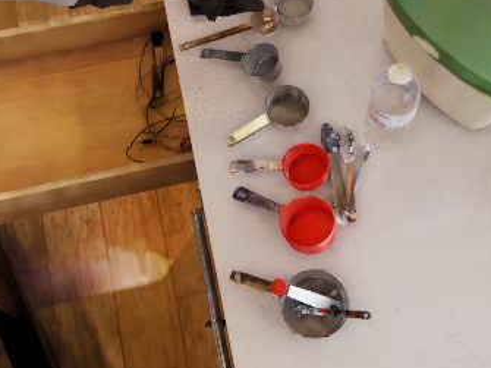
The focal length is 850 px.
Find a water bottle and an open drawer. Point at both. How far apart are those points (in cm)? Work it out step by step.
Water bottle: at (397, 112), depth ≈ 105.5 cm
Open drawer: at (9, 119), depth ≈ 132.5 cm
Offset across the image ≈ 59.0 cm
Depth offset = 132.5 - 105.5 = 27.0 cm
Straight-line distance = √(offset across the image² + depth offset²) = √(59.0² + 27.0²) = 64.9 cm
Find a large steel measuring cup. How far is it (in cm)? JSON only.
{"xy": [318, 324], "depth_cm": 109.7}
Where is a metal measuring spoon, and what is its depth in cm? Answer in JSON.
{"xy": [268, 24], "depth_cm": 123.1}
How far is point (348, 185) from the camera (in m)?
1.16
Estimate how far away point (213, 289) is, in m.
1.18
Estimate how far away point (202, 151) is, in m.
1.17
